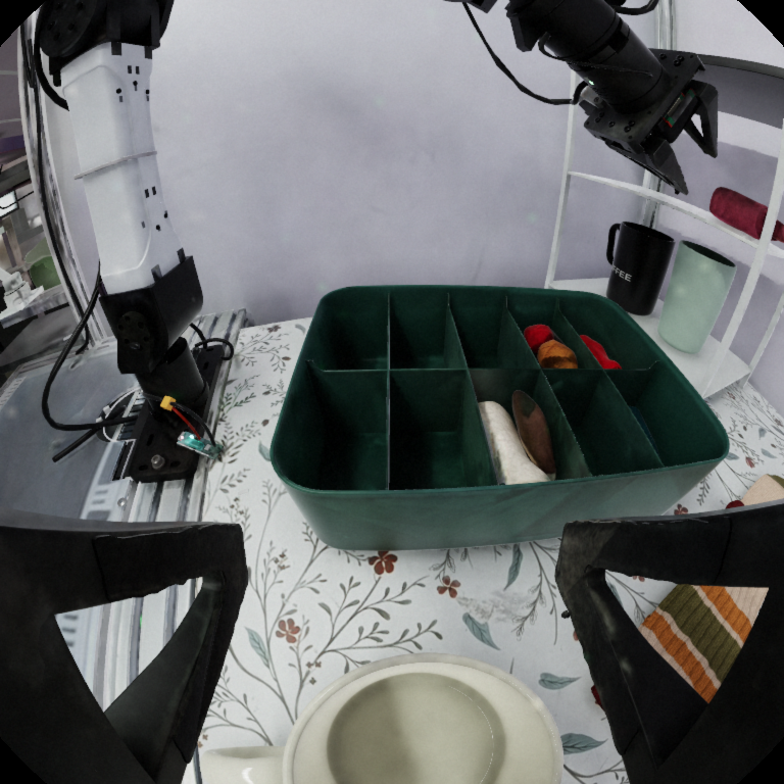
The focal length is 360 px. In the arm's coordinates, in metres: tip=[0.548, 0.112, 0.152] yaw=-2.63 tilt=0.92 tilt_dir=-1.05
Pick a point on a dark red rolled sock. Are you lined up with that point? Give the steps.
Dark red rolled sock: at (744, 216)
Where the gripper would land, going straight down: (402, 654)
Gap right in the picture ≈ 0.344 m
Gap up in the picture ≈ 0.231 m
Picture right, in the arm's axes = (cos(yaw), sin(yaw)) = (cos(-2.63), sin(-2.63)) = (-0.872, -0.490)
Picture up, in the arm's axes = (-sin(yaw), cos(yaw)) = (0.490, -0.872)
Move = gap right * picture right + gap up * picture up = 0.344 * (-0.872, -0.490) + 0.231 * (0.490, -0.872) = (-0.187, -0.370) m
Goal = tip + move = (0.548, 0.112) + (-0.187, -0.370) = (0.361, -0.258) m
Length of the move = sqrt((-0.187)^2 + (-0.370)^2) = 0.415 m
Lined up (within 0.02 m)? 0.415 >= 0.02, so no
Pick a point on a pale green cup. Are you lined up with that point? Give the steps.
Pale green cup: at (697, 302)
Where the gripper would land, going straight down: (402, 654)
Gap right in the picture ≈ 0.345 m
Gap up in the picture ≈ 0.261 m
Picture right, in the arm's axes = (cos(yaw), sin(yaw)) = (cos(-2.63), sin(-2.63)) = (-0.872, -0.490)
Picture up, in the arm's axes = (-sin(yaw), cos(yaw)) = (0.490, -0.872)
Move = gap right * picture right + gap up * picture up = 0.345 * (-0.872, -0.490) + 0.261 * (0.490, -0.872) = (-0.173, -0.397) m
Goal = tip + move = (0.548, 0.112) + (-0.173, -0.397) = (0.375, -0.285) m
Length of the move = sqrt((-0.173)^2 + (-0.397)^2) = 0.433 m
Lined up (within 0.02 m)? 0.433 >= 0.02, so no
